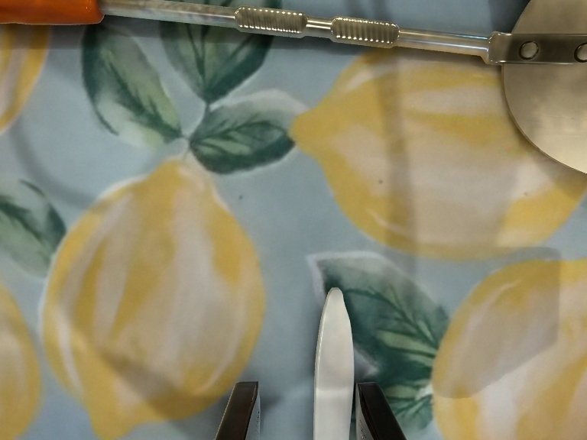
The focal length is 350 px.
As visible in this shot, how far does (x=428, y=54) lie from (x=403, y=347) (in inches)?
3.54

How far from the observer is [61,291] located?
0.109m

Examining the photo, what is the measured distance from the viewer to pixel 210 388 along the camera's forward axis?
4.36 inches

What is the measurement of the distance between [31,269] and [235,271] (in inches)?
2.51

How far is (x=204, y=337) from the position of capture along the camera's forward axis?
11.0 centimetres

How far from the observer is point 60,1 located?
0.094 m

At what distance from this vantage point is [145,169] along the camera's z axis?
0.107 meters

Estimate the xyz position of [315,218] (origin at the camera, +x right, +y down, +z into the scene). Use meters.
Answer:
(0.007, -0.001, 0.108)

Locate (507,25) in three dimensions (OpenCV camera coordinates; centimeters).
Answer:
(6.4, -5.8, 10.4)

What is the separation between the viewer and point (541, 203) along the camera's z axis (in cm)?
10.6

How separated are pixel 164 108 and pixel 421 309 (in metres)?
0.100

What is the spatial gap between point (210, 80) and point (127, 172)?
0.124 feet

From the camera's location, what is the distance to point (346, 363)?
0.106m

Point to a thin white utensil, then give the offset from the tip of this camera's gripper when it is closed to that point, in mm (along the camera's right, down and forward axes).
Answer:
(337,400), offset (9, -4, -2)

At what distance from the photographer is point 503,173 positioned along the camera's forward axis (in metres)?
0.106
